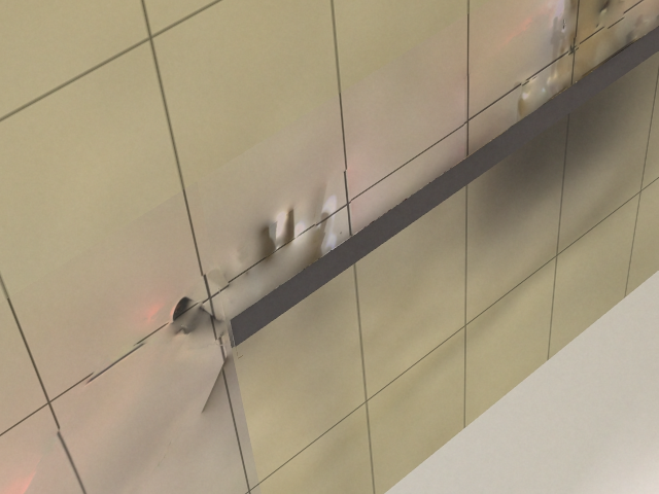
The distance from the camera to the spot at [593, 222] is 10.6 ft.
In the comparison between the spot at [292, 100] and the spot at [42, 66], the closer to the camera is the spot at [42, 66].
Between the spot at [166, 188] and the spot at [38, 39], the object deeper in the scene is the spot at [166, 188].
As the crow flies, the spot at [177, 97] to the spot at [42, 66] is 0.9 ft.
